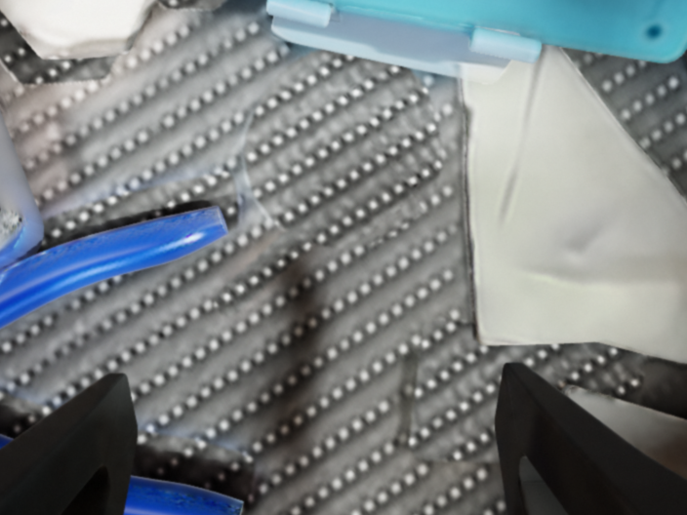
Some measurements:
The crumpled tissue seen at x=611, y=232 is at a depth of 17.7 cm.
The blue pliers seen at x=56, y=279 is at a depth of 16.2 cm.
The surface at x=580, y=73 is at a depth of 18.2 cm.
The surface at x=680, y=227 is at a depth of 17.9 cm.
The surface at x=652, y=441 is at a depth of 17.3 cm.
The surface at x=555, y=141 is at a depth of 18.1 cm.
